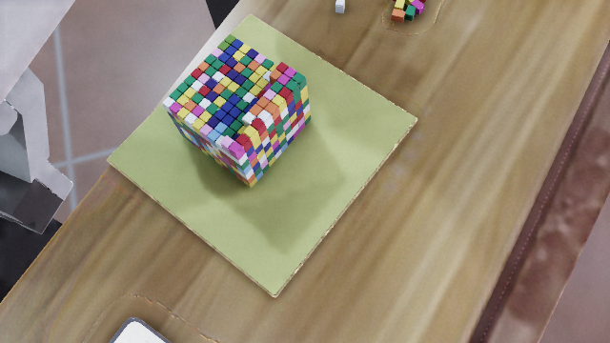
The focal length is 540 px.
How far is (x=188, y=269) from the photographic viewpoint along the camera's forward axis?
1.400 ft

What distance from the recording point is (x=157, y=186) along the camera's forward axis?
452mm

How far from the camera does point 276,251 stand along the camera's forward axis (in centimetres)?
42.3

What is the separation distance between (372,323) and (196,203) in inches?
6.67

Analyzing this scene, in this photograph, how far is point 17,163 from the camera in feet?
0.39

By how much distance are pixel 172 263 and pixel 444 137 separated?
24.7 cm

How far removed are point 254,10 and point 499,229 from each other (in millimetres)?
301

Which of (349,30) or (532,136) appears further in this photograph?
(349,30)

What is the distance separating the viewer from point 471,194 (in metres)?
0.43

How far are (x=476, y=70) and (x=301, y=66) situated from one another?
15.5cm

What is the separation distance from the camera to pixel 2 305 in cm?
42.6

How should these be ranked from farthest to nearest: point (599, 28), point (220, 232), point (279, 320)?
point (599, 28) > point (220, 232) > point (279, 320)

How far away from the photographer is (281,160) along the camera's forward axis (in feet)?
1.49

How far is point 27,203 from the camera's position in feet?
0.40

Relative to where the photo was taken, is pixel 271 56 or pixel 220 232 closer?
pixel 220 232

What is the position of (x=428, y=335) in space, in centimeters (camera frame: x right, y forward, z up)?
(9.0, 39.5, -12.0)

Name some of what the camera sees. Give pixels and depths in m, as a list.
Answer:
- yellow-green board [298,212]: 0.434 m
- multicoloured brick cube [231,96]: 0.415 m

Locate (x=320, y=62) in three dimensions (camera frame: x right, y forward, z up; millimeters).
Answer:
(14, 488, 99)
